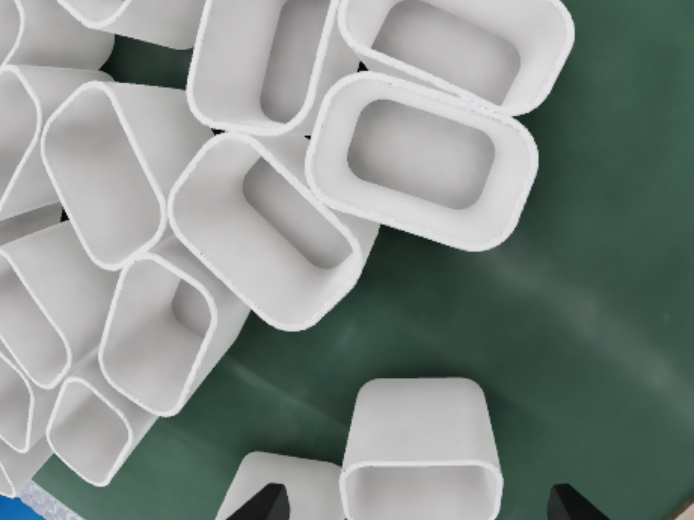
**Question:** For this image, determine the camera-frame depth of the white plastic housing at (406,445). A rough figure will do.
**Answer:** about 4 inches

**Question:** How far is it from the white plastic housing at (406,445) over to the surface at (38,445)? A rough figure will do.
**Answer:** about 6 inches

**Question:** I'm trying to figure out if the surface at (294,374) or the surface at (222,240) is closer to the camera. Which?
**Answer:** the surface at (222,240)

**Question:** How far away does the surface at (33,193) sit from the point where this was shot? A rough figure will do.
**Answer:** about 4 inches

